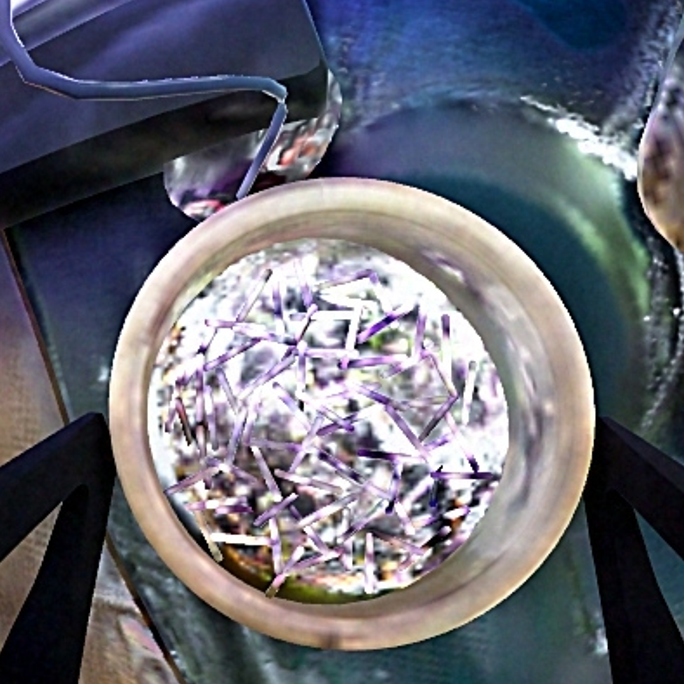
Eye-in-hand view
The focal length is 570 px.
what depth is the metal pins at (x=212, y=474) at 11 centimetres
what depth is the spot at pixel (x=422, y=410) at 11 centimetres
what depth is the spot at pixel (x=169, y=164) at 12 centimetres
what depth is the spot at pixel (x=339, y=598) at 11 centimetres
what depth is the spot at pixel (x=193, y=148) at 12 centimetres
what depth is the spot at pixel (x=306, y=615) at 10 centimetres
